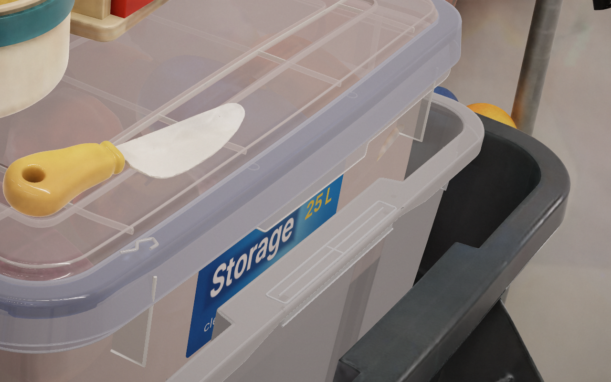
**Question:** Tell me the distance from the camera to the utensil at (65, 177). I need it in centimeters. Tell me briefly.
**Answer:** Roughly 56.1 centimetres from the viewpoint.

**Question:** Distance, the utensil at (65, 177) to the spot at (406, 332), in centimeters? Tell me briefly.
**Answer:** roughly 18.0 centimetres

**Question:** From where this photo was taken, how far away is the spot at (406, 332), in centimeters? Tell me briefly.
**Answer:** 63.9 centimetres from the camera.

